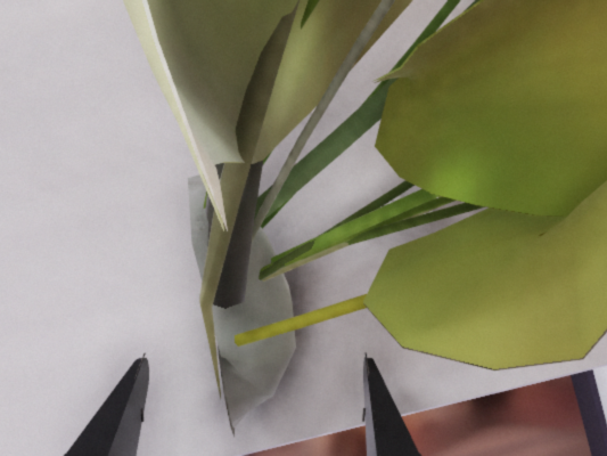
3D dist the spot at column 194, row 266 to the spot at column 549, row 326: 94 mm
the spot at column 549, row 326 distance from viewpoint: 69 mm
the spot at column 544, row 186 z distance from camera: 88 mm
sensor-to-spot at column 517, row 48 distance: 86 mm
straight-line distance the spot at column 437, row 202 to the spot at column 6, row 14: 110 mm
